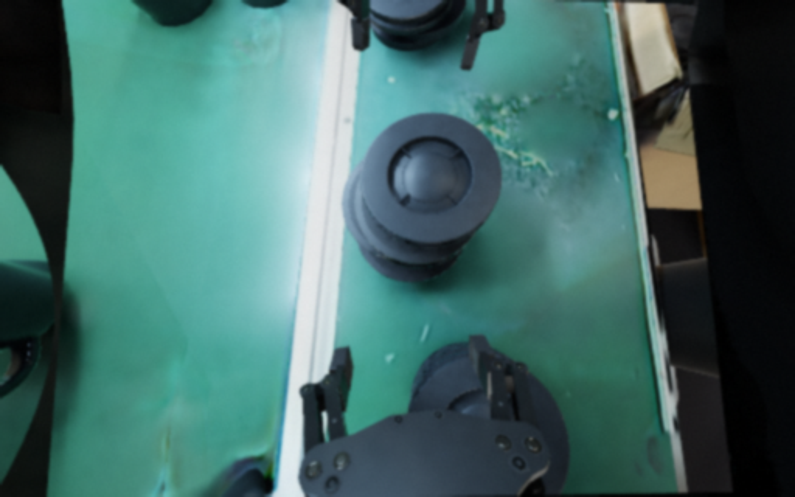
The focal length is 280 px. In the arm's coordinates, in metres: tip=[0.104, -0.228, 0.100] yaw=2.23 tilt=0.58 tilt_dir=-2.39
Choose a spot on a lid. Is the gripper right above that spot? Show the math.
Lid: pixel (440, 30)
Going straight down, the gripper lands at: (413, 329)
Error right in the picture ≈ 0.072 m
Error up in the picture ≈ 0.356 m
Picture right, in the arm's axes = (cos(yaw), sin(yaw)) = (cos(2.23), sin(2.23)) = (-0.612, 0.790)
Picture up, in the arm's axes = (-sin(yaw), cos(yaw)) = (-0.790, -0.612)
Move = error right × picture right + error up × picture up = 0.072 × (-0.612, 0.790) + 0.356 × (-0.790, -0.612) = (-0.325, -0.161) m
Goal = tip + move = (0.104, -0.228) + (-0.325, -0.161) = (-0.221, -0.389) m
Length of the move = √((-0.325)² + (-0.161)²) = 0.363 m
Lined up (within 0.02 m)? 0.363 ≥ 0.02, so no
